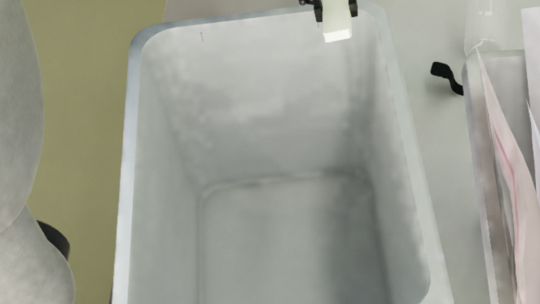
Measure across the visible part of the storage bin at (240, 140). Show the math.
Actual size ≈ 29.6 cm
Opposite edges: (115, 244), (432, 206)
Size in pixels = √((432 - 115)² + (244 - 206)²) = 319 px
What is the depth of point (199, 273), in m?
1.141
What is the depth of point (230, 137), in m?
1.181
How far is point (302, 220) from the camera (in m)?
1.190
